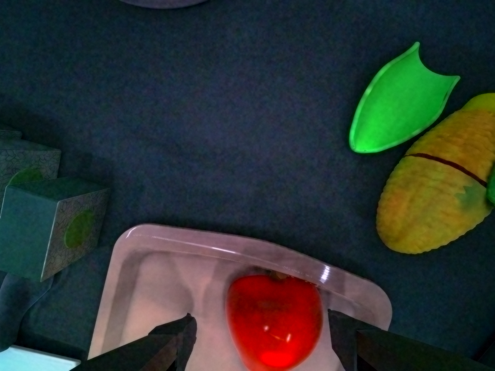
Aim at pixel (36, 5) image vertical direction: up
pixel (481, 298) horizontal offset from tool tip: right 13 centimetres
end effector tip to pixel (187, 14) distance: 16 centimetres
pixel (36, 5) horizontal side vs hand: left
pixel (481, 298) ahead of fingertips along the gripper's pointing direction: 1 centimetre
